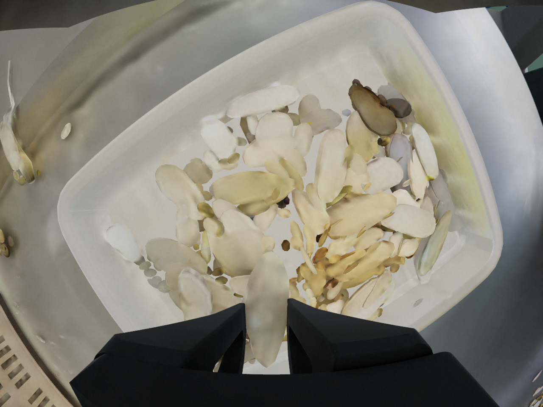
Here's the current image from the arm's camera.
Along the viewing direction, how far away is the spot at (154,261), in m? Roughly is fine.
0.15 m
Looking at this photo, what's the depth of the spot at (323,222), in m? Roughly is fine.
0.13 m
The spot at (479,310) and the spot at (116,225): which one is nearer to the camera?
the spot at (116,225)
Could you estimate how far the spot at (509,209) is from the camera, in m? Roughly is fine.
0.17 m
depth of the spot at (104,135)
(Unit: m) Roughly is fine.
0.16 m
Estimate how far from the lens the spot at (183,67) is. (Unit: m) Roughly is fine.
0.16 m
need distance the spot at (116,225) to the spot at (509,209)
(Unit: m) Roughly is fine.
0.32 m
